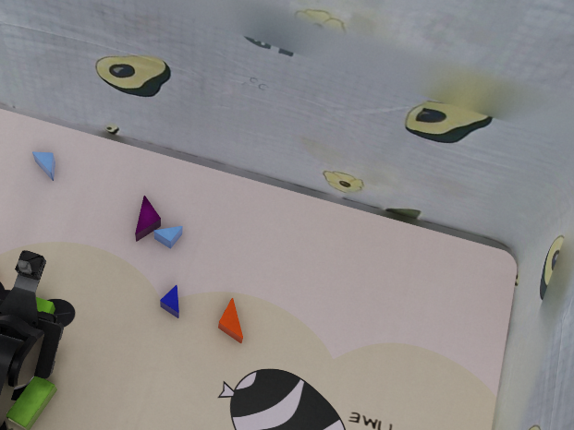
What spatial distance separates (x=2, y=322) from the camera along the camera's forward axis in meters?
0.99

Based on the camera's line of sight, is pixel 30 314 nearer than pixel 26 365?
No

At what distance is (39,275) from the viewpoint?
3.367 feet

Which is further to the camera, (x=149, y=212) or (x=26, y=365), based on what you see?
(x=149, y=212)

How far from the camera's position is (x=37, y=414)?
3.590ft

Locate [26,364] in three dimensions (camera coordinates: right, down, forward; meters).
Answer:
(-0.274, 0.157, 0.965)

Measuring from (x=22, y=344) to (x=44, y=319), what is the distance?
0.08 metres

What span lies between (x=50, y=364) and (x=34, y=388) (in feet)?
0.24

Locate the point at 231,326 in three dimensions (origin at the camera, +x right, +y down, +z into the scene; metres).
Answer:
(-0.069, 0.138, 1.149)

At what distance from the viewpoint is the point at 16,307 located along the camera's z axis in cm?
103.0

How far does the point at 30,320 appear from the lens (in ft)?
3.38

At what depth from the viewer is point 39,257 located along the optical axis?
1.02 metres

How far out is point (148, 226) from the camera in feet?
3.89

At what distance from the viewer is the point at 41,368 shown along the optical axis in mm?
1041

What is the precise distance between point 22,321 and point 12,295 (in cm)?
3.7

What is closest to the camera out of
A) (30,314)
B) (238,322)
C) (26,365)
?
(26,365)

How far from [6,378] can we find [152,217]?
32.7cm
